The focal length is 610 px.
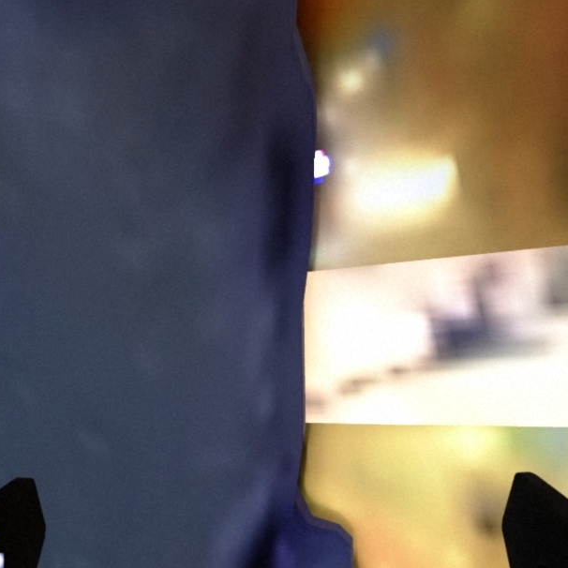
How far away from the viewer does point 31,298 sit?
0.15 m

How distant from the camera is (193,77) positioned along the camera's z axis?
12.7cm

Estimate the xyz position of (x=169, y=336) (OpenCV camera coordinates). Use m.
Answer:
(-0.027, 0.012, 0.142)

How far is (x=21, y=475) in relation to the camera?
17.3 cm

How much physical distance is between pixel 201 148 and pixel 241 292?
0.03 meters

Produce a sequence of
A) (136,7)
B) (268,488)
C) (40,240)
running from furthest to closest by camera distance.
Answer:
(268,488), (40,240), (136,7)

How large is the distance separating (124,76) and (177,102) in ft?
0.04

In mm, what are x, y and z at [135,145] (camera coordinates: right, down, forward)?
(-31, -29, 130)

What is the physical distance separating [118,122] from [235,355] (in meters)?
0.06

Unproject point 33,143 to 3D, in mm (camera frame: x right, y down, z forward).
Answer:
(-54, -30, 134)

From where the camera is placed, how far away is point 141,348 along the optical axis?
143mm

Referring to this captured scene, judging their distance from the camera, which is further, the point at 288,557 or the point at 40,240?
the point at 288,557

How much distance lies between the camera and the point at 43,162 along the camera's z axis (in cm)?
13.5

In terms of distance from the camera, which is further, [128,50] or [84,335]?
[84,335]

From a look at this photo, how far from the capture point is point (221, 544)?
165 mm

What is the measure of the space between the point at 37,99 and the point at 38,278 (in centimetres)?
4.1

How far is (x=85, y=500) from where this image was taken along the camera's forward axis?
0.16 meters

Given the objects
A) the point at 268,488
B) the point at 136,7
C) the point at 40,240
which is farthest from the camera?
the point at 268,488

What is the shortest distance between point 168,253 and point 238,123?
0.105ft

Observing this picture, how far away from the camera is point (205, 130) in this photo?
131 mm

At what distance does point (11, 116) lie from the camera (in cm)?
13.5

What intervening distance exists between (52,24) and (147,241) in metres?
0.05

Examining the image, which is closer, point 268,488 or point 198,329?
point 198,329
